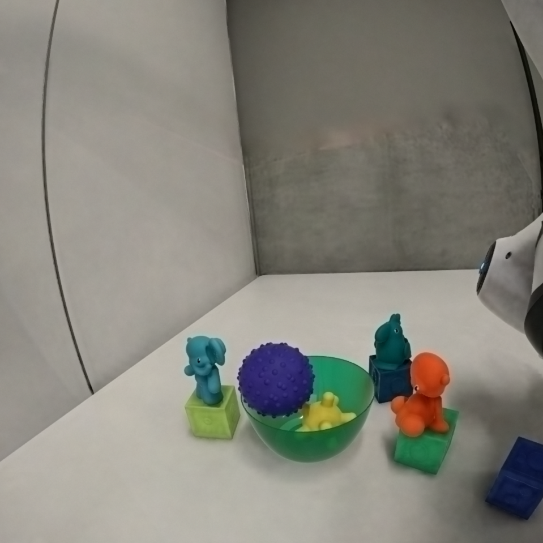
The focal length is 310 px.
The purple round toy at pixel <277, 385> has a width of 7.8 cm.
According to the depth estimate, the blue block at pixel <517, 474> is 16.3 cm from the camera.
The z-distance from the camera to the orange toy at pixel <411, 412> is 26.0 cm.
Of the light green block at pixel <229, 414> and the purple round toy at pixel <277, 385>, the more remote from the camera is the light green block.
